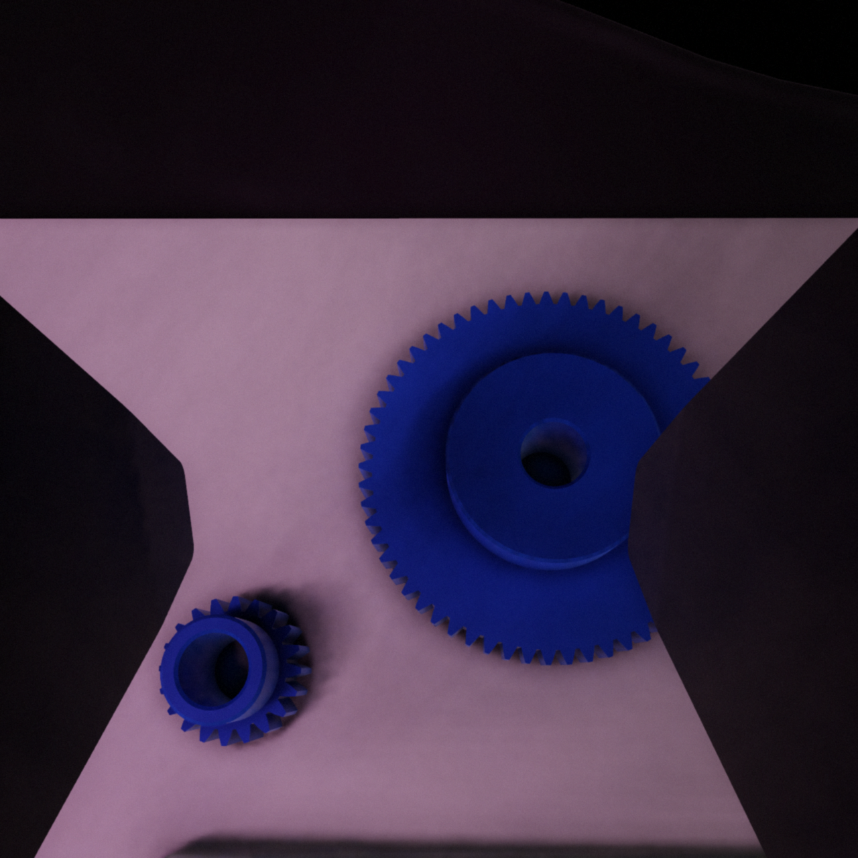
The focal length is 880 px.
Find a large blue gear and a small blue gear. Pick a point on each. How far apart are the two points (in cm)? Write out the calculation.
Large blue gear: pixel (470, 414), depth ~ 13.6 cm
Small blue gear: pixel (225, 714), depth ~ 12.5 cm
Difference across the image ~ 5.6 cm
Depth difference = 13.6 - 12.5 = 1.1 cm
Distance = sqrt(difference across the image**2 + depth difference**2) = sqrt(5.6**2 + 1.1**2) = 5.7 cm
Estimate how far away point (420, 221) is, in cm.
16.7
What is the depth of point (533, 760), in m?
0.141
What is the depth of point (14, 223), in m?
0.170
